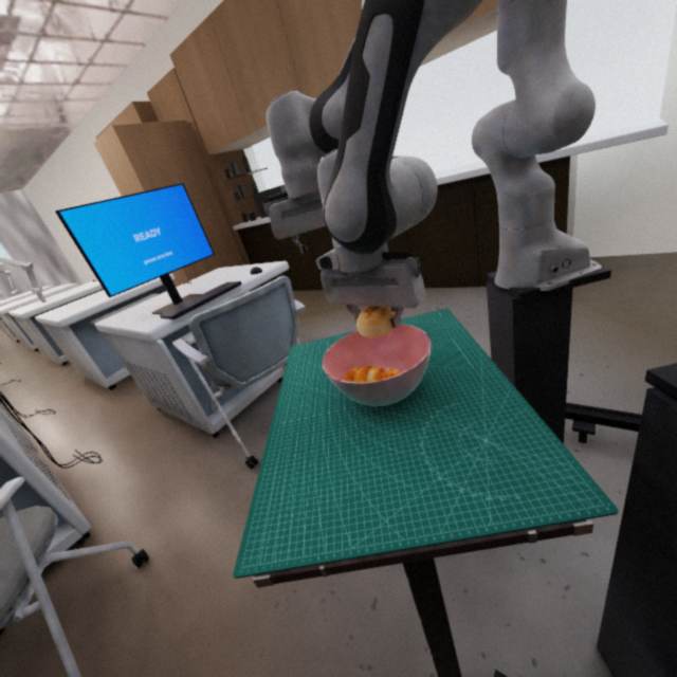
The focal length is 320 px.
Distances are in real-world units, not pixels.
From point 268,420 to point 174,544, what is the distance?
0.742m

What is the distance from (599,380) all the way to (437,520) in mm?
1599

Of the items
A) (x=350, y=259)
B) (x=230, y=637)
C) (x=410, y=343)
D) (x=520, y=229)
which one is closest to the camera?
(x=350, y=259)

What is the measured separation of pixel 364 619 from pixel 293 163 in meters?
1.243

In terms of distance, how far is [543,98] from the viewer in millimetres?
575

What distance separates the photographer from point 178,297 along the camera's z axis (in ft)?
6.227

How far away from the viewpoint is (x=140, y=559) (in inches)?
51.34

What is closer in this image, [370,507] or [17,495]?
[370,507]

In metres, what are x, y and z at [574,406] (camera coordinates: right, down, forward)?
(0.942, 0.272, 1.291)

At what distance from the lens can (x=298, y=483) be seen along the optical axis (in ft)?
1.626

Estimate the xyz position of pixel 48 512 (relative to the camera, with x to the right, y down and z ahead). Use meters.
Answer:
(-0.959, 0.574, 1.070)

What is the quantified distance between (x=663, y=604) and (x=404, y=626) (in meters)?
0.660

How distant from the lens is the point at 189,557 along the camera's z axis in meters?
1.294

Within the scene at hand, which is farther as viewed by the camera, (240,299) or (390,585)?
(240,299)

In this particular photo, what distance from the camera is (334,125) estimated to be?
1.804 ft

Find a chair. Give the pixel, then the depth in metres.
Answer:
(36, 529), 1.001 metres

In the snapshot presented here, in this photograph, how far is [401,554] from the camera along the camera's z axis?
1.221 feet

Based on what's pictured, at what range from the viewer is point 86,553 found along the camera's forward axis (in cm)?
110.5
